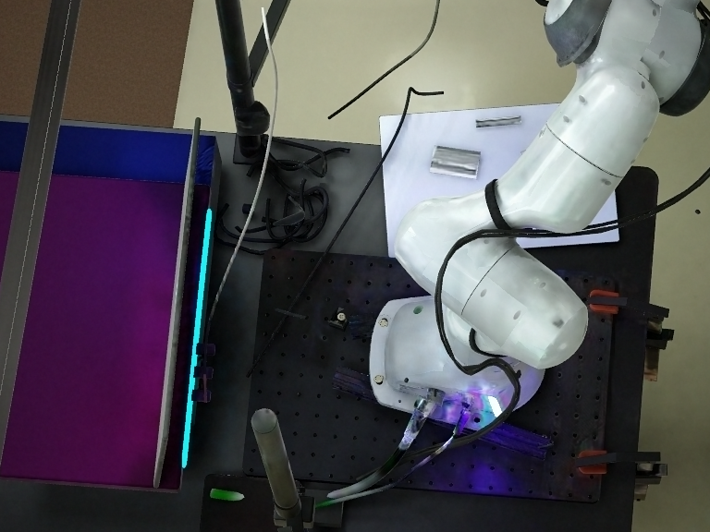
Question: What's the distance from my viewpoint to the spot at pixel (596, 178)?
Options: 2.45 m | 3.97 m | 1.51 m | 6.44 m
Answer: 3.97 m

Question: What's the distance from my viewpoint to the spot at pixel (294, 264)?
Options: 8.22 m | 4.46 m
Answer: 4.46 m

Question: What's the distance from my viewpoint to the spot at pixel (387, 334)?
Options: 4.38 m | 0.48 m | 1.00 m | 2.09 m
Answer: 4.38 m

